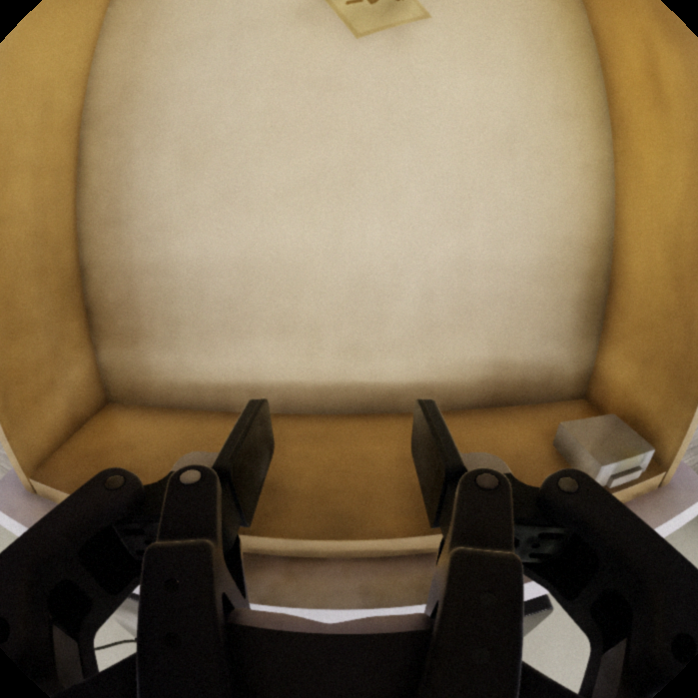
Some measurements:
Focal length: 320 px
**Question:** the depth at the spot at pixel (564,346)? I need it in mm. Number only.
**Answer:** 155

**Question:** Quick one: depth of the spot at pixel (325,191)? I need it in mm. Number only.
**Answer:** 128

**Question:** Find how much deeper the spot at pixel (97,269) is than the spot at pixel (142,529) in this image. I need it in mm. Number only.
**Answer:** 83

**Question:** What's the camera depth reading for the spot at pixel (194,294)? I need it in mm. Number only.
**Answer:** 143

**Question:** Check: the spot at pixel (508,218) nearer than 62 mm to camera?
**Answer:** no

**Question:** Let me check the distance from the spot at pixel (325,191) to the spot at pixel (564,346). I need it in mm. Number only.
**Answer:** 153

